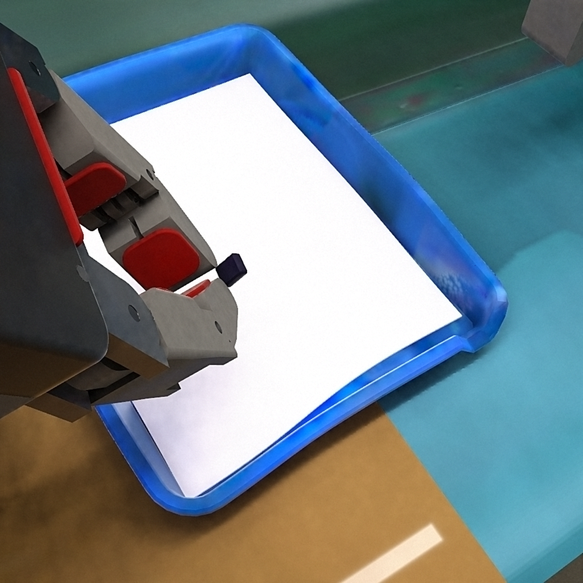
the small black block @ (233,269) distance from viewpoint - 0.336 m
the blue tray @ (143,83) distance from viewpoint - 0.504 m
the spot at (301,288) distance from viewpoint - 0.438 m
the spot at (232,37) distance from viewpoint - 0.527 m
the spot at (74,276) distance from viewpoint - 0.179 m
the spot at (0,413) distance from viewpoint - 0.171 m
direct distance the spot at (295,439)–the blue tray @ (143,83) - 0.299 m
